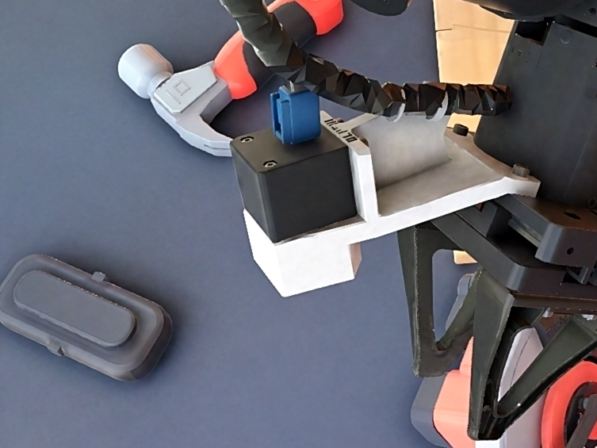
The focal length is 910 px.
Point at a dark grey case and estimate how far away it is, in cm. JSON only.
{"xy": [116, 331], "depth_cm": 53.8}
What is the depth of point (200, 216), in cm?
59.3
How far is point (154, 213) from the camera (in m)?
0.597
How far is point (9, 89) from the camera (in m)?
0.645
